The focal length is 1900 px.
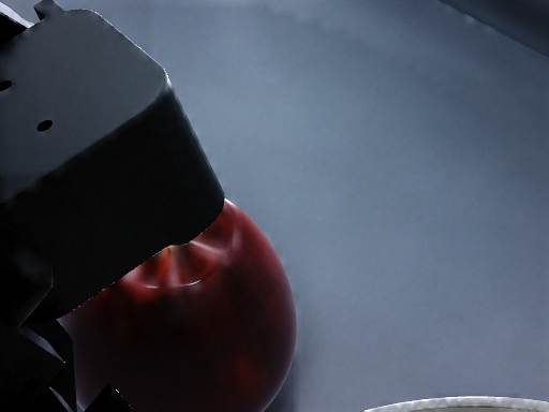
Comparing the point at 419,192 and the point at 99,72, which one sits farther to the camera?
the point at 419,192

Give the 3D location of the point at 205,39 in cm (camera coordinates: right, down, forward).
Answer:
(-2.6, -6.2, 70.3)

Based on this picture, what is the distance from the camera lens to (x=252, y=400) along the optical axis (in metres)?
0.573

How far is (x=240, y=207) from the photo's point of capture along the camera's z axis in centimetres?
65.6

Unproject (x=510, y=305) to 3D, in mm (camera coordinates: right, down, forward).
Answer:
(78, 33, 630)

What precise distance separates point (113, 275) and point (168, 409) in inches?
8.25

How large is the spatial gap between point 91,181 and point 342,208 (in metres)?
0.315

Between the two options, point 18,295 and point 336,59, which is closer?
point 18,295

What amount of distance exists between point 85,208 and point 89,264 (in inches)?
0.47

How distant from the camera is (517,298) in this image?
632 millimetres

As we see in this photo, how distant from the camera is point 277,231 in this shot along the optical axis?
2.132ft

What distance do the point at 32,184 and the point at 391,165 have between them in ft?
1.107

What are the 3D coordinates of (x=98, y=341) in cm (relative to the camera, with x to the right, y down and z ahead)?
(-5.1, 3.9, 55.1)

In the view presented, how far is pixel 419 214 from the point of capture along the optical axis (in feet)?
2.144

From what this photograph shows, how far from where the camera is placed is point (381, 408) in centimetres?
41.7

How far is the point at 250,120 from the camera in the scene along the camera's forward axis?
67.9 centimetres

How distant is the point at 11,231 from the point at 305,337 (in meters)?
0.290

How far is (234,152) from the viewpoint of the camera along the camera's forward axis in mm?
671

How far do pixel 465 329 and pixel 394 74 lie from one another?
0.113m

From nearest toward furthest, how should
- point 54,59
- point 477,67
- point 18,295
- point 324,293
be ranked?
point 18,295 → point 54,59 → point 324,293 → point 477,67

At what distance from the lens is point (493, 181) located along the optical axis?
0.661 m

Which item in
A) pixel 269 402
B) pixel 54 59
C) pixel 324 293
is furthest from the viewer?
pixel 324 293
